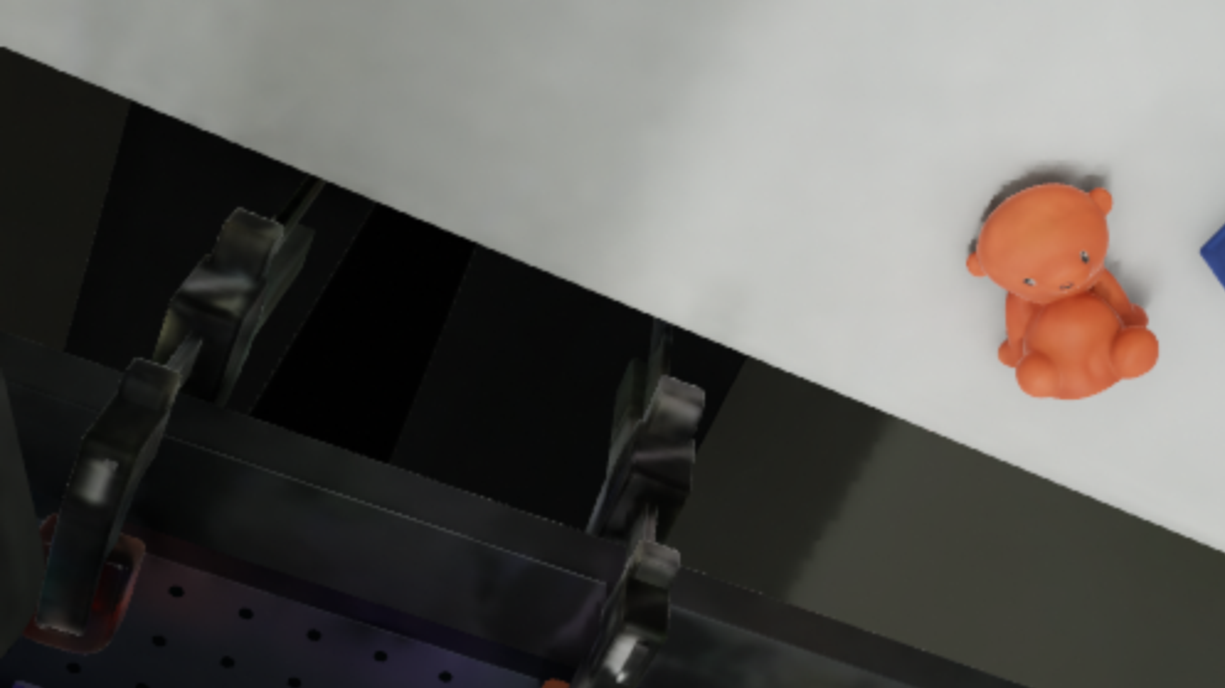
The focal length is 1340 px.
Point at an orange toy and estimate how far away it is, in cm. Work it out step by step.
Pixel: (1058, 277)
Edge pixels: (1024, 190), (1092, 394)
Size in the image = sqrt((1092 - 1024)^2 + (394 - 190)^2) = 215 px
Physical size ≈ 8.8 cm
Distance = focal length * physical size / size in the image = 1340 * 8.8 / 215 = 54.8 cm
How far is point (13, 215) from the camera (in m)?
1.207
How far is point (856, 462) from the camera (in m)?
1.355
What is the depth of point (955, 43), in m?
0.528
